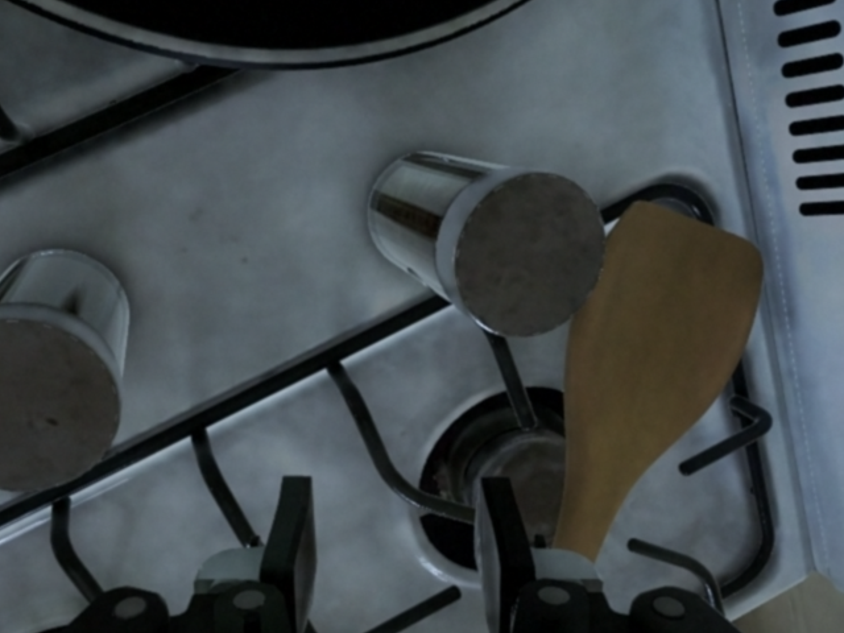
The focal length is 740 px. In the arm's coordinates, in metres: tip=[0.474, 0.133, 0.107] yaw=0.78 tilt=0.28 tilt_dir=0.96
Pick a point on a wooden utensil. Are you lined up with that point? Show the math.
Wooden utensil: pixel (675, 288)
Where the gripper would land: (303, 351)
Offset right in the picture ≈ 0.136 m
Offset up in the picture ≈ 0.023 m
Picture right, in the arm's axes = (cos(yaw), sin(yaw)) = (cos(0.78), sin(0.78)) = (0.711, 0.703)
Picture up, in the arm's axes = (-sin(yaw), cos(yaw)) = (-0.703, 0.711)
Move = offset right * picture right + offset up * picture up = 0.136 * (0.711, 0.703) + 0.023 * (-0.703, 0.711) = (0.081, 0.112) m
Goal = tip + move = (0.474, 0.133) + (0.081, 0.112) = (0.555, 0.245) m
Length of the move = sqrt(0.081^2 + 0.112^2) = 0.138 m
Lined up (within 0.02 m)? 0.138 >= 0.02, so no
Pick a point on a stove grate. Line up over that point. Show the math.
Stove grate: pixel (203, 451)
Where the gripper would land: (303, 351)
Offset right in the picture ≈ -0.041 m
Offset up in the picture ≈ -0.030 m
Picture right, in the arm's axes = (cos(yaw), sin(yaw)) = (cos(0.78), sin(0.78)) = (0.711, 0.703)
Picture up, in the arm's axes = (-sin(yaw), cos(yaw)) = (-0.703, 0.711)
Move = offset right * picture right + offset up * picture up = -0.041 * (0.711, 0.703) + (-0.030) * (-0.703, 0.711) = (-0.008, -0.050) m
Goal = tip + move = (0.474, 0.133) + (-0.008, -0.050) = (0.466, 0.083) m
Length of the move = sqrt((-0.008)^2 + (-0.050)^2) = 0.051 m
Lined up before moving (within 0.02 m)? 0.051 >= 0.02, so no
